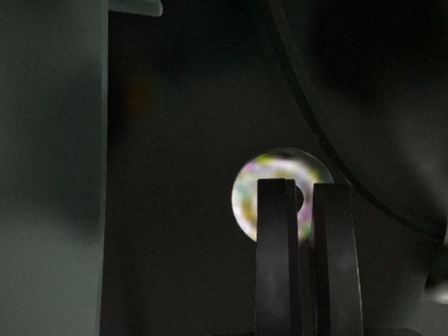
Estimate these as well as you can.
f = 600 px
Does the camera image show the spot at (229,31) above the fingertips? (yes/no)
Yes.
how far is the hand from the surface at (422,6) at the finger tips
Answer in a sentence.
The gap from the gripper tips to the surface at (422,6) is around 0.047 m.
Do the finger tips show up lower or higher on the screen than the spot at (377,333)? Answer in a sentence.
The finger tips are higher in the frame.
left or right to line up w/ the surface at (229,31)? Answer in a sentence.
In this image, the surface at (229,31) sits on the gripper's left.
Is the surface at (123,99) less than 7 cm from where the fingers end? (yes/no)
Yes.
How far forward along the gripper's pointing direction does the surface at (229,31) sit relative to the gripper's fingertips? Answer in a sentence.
Along the tool axis, the surface at (229,31) sits beyond the tool tip by 0.026 m.
